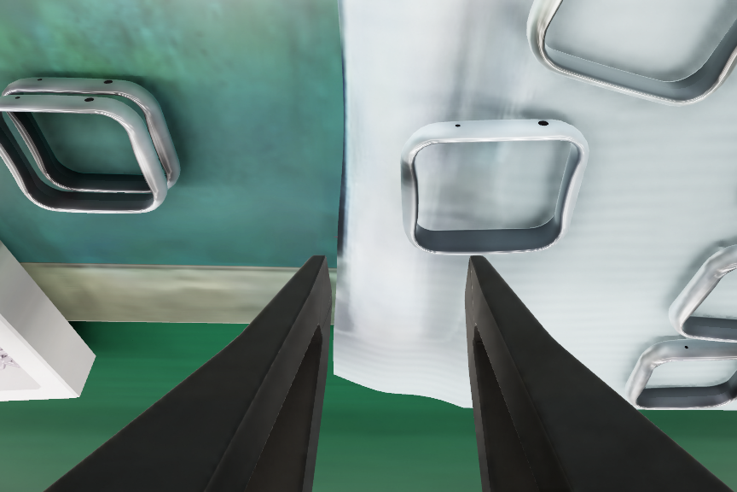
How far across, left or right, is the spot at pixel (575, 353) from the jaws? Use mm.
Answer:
The lateral shift required before the jaws line up with the spot at pixel (575, 353) is 68 millimetres right.
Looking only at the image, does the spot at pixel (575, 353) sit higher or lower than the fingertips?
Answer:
The spot at pixel (575, 353) is lower in the image.
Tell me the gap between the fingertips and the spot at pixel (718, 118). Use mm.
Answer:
From the end effector fingertips to the spot at pixel (718, 118) it is 87 millimetres.
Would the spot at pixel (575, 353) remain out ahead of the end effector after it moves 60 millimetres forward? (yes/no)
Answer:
No.
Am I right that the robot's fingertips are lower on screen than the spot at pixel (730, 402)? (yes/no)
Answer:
No.
